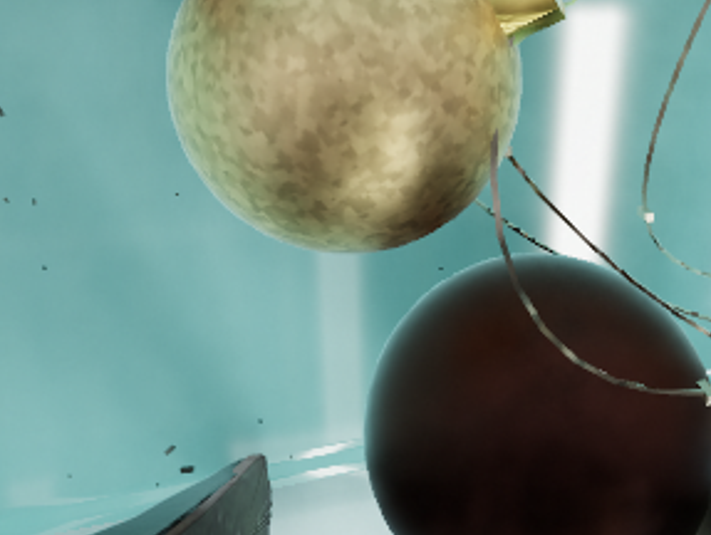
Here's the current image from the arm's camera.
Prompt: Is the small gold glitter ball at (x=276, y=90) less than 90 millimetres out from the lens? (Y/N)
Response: Y

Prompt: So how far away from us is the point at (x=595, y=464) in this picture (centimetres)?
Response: 8.8 centimetres

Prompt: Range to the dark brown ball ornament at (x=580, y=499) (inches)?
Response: 3.5 inches

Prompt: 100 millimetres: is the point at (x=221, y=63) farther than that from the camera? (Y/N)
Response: N

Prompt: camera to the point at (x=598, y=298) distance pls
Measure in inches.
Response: 3.8 inches

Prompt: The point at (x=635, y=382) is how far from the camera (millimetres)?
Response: 90 millimetres

